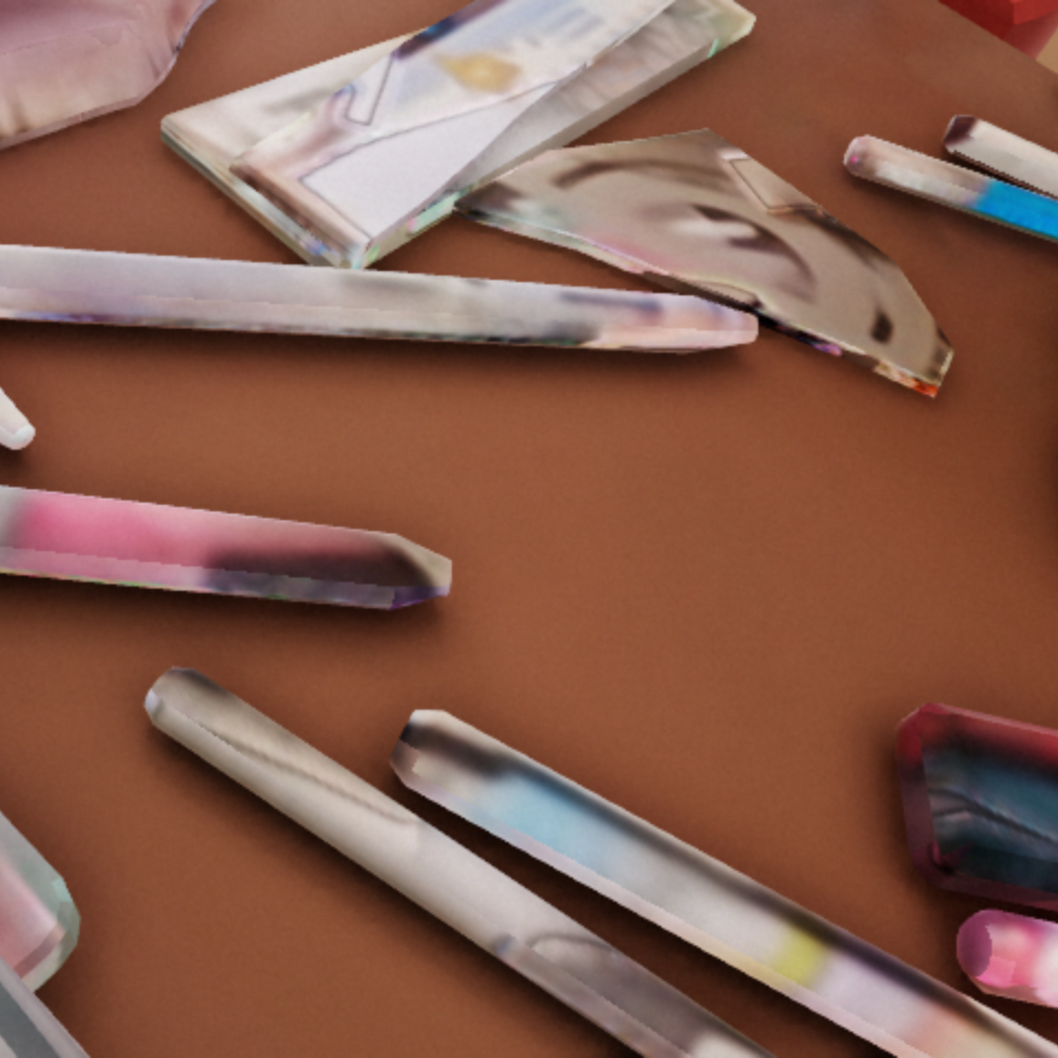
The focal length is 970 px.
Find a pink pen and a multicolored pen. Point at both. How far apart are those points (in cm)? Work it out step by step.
Pink pen: at (364, 574), depth ≈ 13.0 cm
Multicolored pen: at (854, 992), depth ≈ 11.4 cm
Difference in the image plane ≈ 7.7 cm
Depth difference = 13.0 - 11.4 = 1.6 cm
Total distance = sqrt(difference in the image plane^2 + depth difference^2) = sqrt(7.7^2 + 1.6^2) = 7.9 cm
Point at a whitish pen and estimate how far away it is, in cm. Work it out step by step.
Position in the image: (65, 292)
Edges: (348, 337), (353, 269)
Size in the image = sqrt((353 - 348)^2 + (337 - 269)^2) = 68 px
True size ≈ 1.1 cm
Depth = focal length * true size / size in the image = 970 * 1.1 / 68 = 15.7 cm
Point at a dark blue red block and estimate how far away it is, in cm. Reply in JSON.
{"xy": [1026, 818], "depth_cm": 13.0}
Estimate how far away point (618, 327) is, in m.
0.174
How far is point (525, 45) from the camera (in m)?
0.221
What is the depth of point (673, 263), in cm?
19.6
